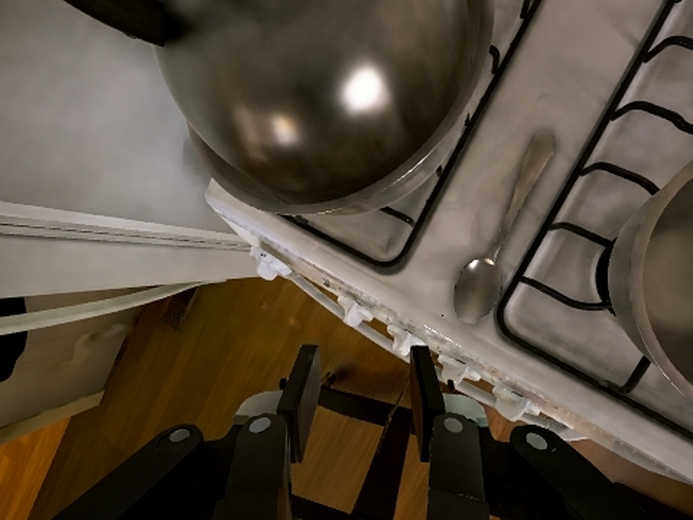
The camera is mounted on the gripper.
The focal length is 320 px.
[INFO] how much farther the white panel at (5, 267) is than the round metal container at (231, 184) (inches): 5
[INFO] the surface at (179, 211) distance from viewpoint (inches): 20
[INFO] dist the burner grate at (441, 172) to the spoon at (468, 293) (inches): 5
[INFO] farther item, the burner grate at (441, 172) vs the knob at (360, 315): knob
[INFO] proximity winner the spoon at (468, 293) vs the surface at (477, 434): surface at (477, 434)
[INFO] 3D dist the round metal container at (231, 184) to the white panel at (5, 267) (inches): 11
[INFO] the surface at (68, 345) depth from viewpoint (inches): 55
[INFO] the surface at (517, 494) camera range (inches): 3
